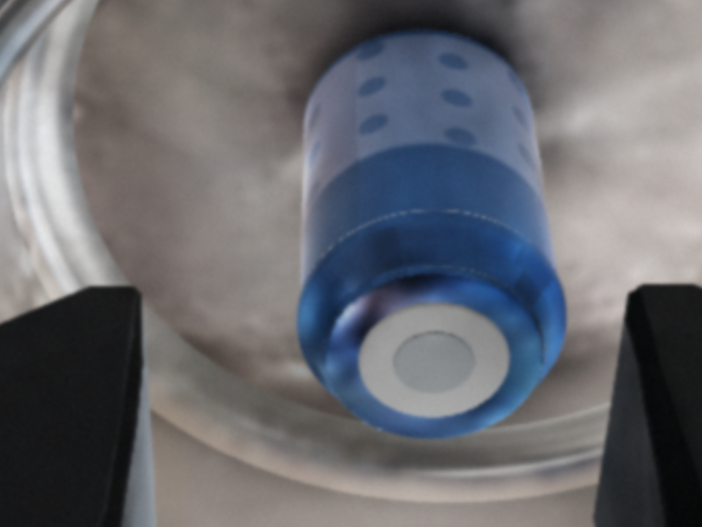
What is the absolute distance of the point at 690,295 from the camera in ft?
0.468

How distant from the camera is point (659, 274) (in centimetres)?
18.8

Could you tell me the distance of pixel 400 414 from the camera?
152 millimetres

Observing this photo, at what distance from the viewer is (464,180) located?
150 mm

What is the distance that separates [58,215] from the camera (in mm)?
182

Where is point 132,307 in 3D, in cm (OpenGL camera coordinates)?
(-1.7, -0.3, -14.3)

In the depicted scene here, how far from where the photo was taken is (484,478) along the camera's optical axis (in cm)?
20.3

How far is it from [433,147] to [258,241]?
0.037m

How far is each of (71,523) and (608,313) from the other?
85mm

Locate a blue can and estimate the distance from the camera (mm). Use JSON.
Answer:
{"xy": [429, 130], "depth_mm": 155}

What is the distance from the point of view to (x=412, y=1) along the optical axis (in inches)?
6.63

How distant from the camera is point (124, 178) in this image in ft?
0.592

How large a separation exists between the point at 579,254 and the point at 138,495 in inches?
2.69

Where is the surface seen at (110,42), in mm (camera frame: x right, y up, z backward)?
(-22, 21, -171)
